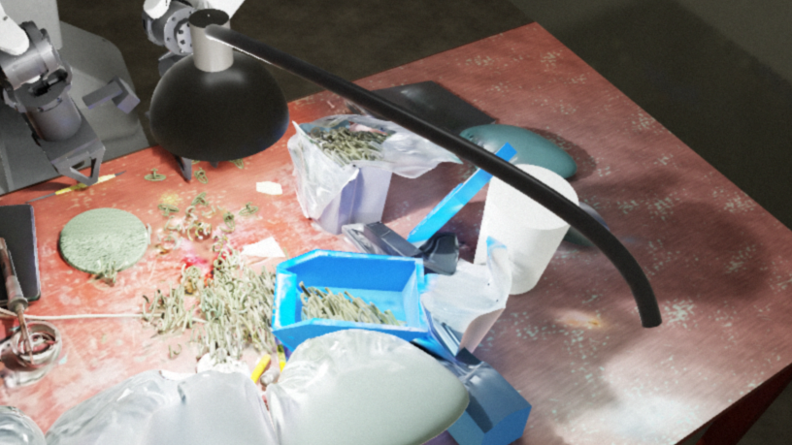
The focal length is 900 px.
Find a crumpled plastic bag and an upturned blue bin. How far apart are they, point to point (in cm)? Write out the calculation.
Crumpled plastic bag: pixel (476, 308), depth: about 110.9 cm
Upturned blue bin: pixel (446, 206), depth: about 115.6 cm
Difference in the image plane: about 13.3 cm
Depth difference = 115.6 - 110.9 = 4.7 cm
Total distance = sqrt(difference in the image plane^2 + depth difference^2) = sqrt(13.3^2 + 4.7^2) = 14.1 cm
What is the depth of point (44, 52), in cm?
103.3
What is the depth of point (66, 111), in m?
1.114
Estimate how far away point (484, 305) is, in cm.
112.2
